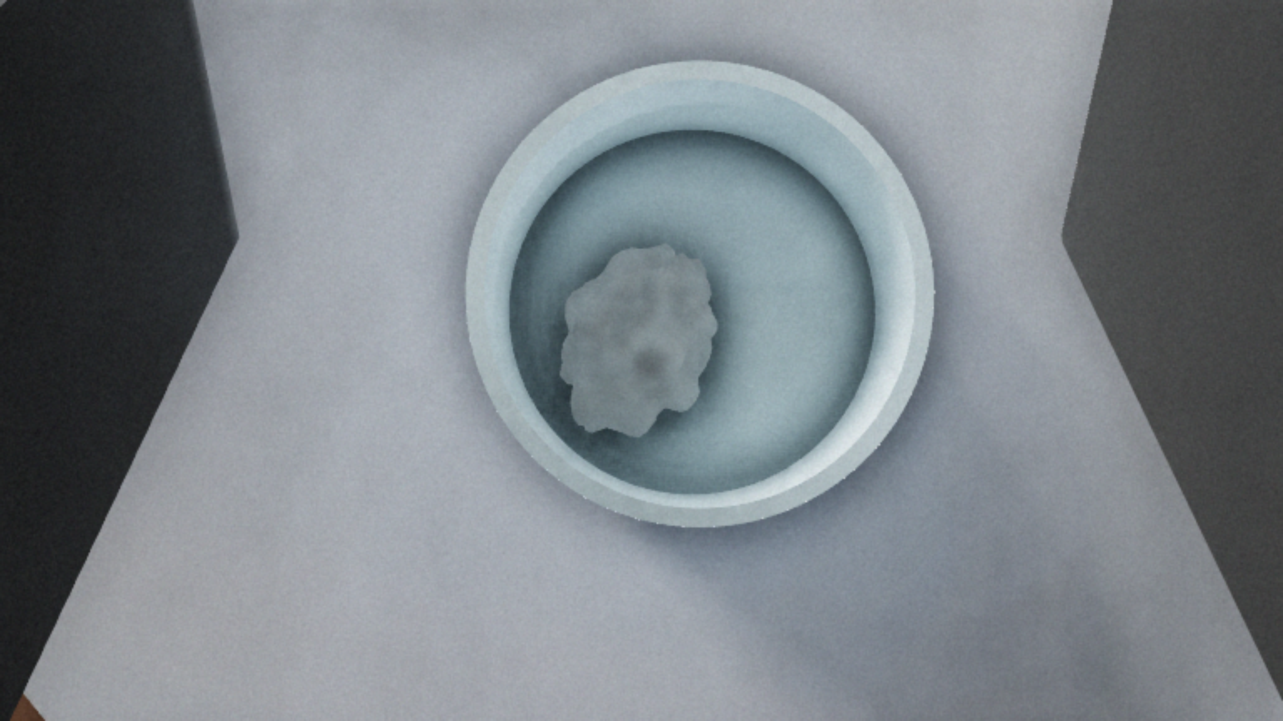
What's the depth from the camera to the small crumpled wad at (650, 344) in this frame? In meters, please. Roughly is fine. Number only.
0.12

